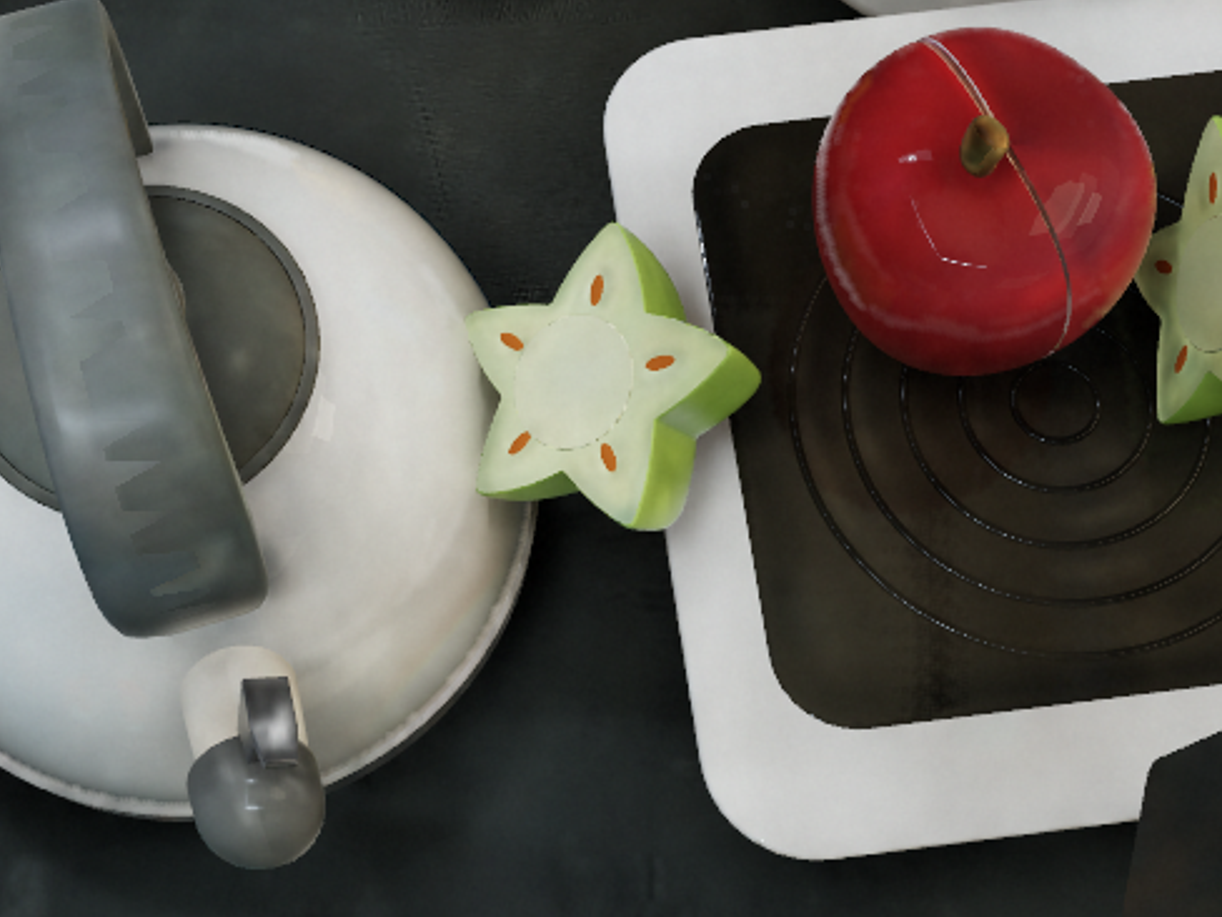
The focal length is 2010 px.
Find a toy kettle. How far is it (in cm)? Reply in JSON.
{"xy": [194, 657], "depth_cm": 31.3}
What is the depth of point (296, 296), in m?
0.315
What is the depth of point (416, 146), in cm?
40.3
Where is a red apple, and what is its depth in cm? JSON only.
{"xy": [1075, 149], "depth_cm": 30.3}
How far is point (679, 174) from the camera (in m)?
0.363
